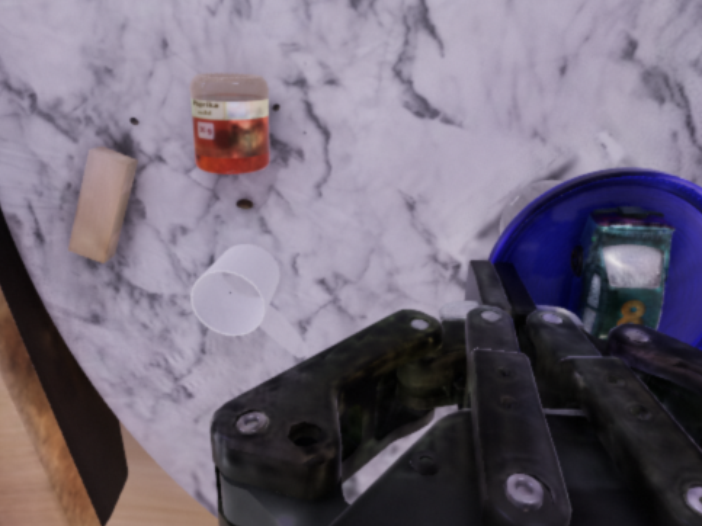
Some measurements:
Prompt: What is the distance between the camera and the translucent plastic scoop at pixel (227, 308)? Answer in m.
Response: Looks like 0.349 m.

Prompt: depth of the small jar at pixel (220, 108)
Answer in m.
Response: About 0.272 m from the camera.

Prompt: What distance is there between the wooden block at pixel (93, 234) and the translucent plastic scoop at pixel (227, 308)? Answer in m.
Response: Straight line: 0.102 m.

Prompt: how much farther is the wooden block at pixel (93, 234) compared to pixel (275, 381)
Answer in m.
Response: Roughly 0.244 m.

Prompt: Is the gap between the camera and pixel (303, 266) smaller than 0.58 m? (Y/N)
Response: Y

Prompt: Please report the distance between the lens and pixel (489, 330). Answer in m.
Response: 0.115 m from the camera.

